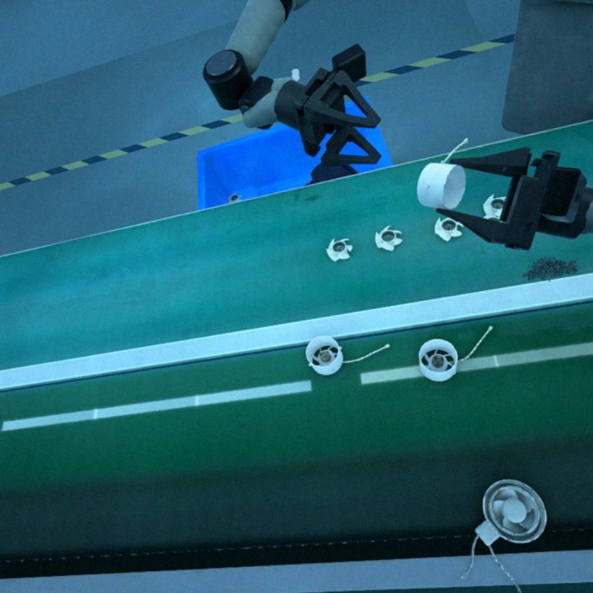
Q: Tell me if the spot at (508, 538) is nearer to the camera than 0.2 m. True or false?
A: false
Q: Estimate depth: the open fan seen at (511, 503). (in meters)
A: 0.493 m, roughly.
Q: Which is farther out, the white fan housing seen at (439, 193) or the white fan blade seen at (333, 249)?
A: The white fan blade is the farther one.
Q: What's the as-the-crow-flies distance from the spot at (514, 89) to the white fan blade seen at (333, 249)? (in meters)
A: Roughly 0.478 m.
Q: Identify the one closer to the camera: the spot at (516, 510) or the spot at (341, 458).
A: It looks like the spot at (516, 510) is nearer.
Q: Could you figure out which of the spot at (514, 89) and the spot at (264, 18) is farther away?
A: The farther one is the spot at (514, 89).
